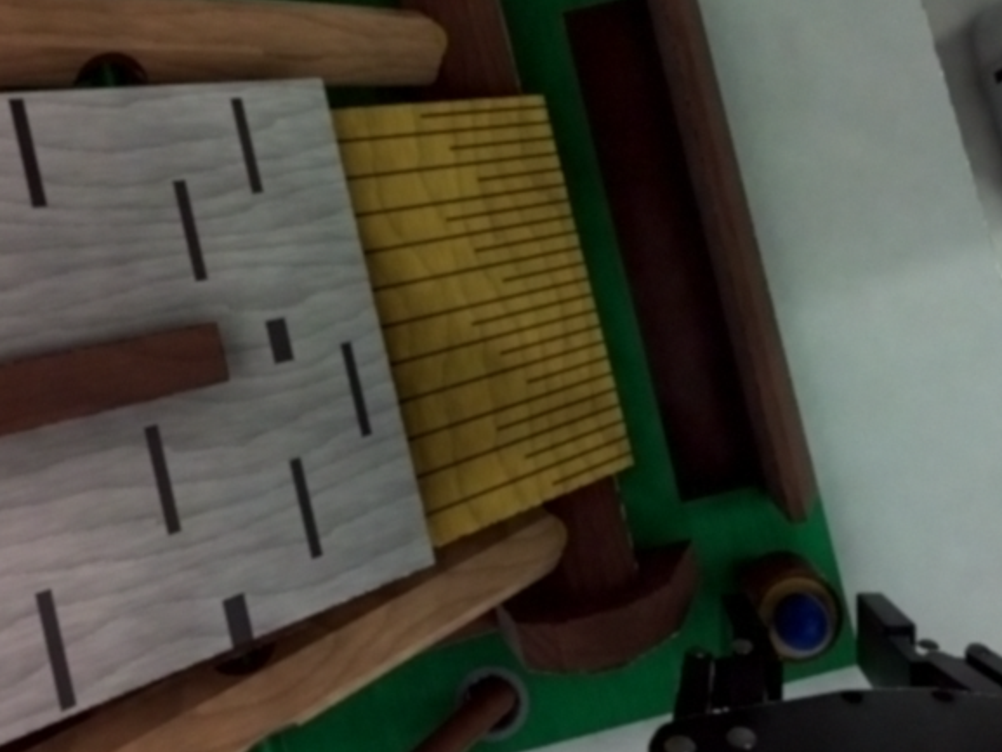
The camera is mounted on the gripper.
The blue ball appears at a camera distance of 18.3 centimetres.
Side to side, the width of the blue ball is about 1.4 centimetres.
